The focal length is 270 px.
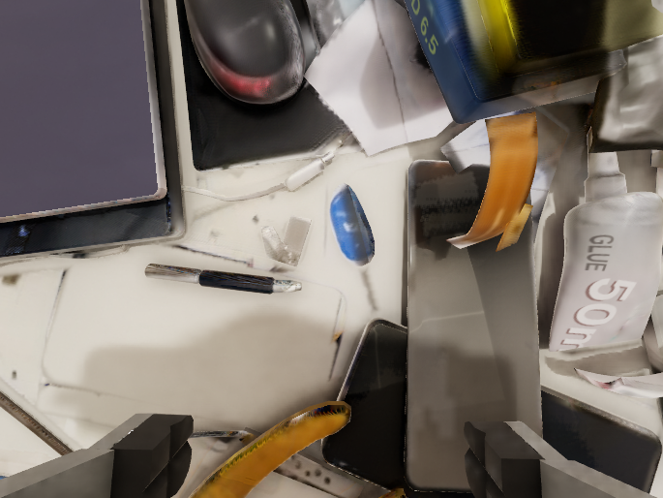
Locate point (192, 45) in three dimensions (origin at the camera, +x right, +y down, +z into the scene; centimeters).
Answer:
(-7.9, -11.6, 14.8)

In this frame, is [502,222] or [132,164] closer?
[502,222]

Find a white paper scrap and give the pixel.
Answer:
(408,96)

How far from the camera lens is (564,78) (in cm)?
9.1

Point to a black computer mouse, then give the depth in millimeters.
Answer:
[237, 49], 122 millimeters

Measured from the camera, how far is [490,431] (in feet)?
0.226

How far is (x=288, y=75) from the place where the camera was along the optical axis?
0.130m

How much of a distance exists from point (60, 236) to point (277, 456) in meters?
0.150

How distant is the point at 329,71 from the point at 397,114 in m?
0.042

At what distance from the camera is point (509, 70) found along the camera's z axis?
0.088 m

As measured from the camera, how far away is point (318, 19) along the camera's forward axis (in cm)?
13.6

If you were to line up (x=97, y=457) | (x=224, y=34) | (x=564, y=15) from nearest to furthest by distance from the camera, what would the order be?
1. (x=97, y=457)
2. (x=564, y=15)
3. (x=224, y=34)

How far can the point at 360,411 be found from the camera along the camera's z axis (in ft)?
0.446

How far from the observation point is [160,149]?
12.5cm

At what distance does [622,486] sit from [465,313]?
85mm

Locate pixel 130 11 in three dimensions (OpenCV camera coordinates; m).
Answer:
(-0.096, -0.114, 0.124)

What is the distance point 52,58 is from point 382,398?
0.228 m

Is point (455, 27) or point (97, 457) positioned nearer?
point (97, 457)

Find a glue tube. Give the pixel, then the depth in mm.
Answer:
(621, 276), 116 mm

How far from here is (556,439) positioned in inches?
5.24
